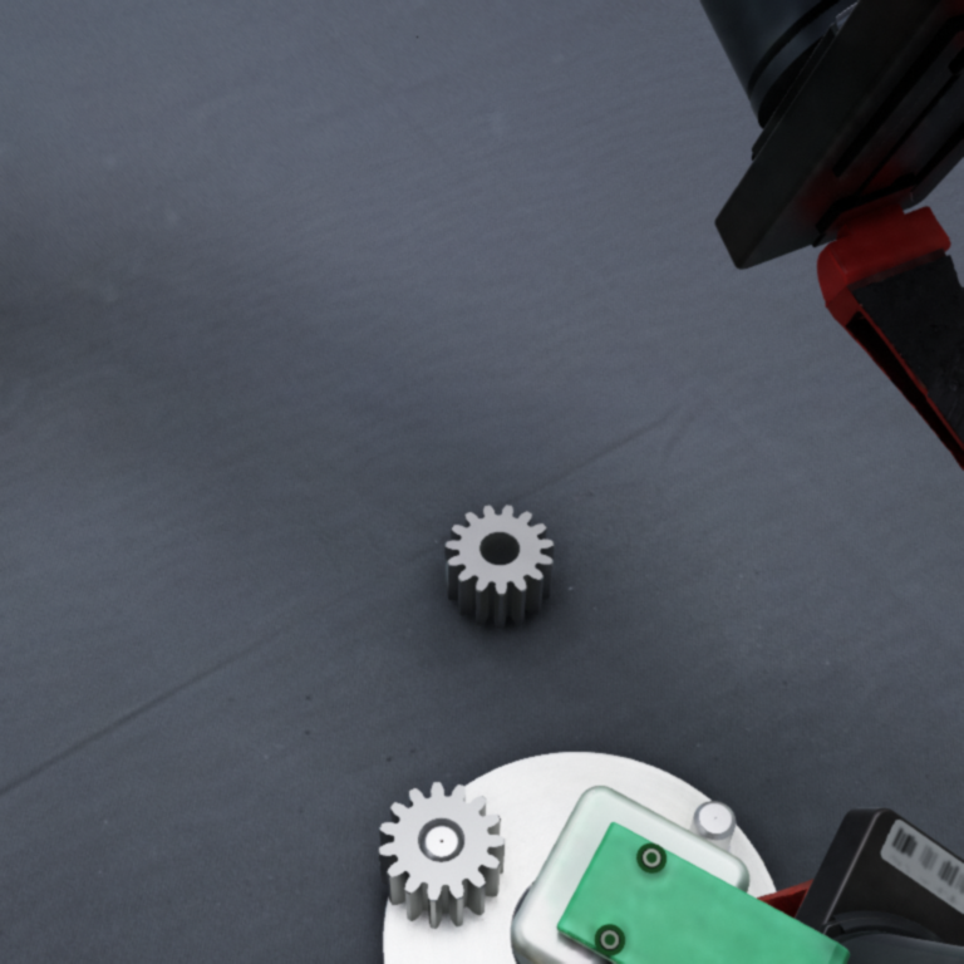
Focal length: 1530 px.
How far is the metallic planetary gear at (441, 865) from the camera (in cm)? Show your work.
Real size ≈ 4.5 cm
Opposite edges: (441, 784), (441, 921)
Size in pixels = 921 - 784 = 137 px
Distance = focal length · real size / size in pixels = 1530 · 4.5 / 137 = 50.3 cm
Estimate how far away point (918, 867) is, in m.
0.362
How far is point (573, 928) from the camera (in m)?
0.325
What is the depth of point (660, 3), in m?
0.837
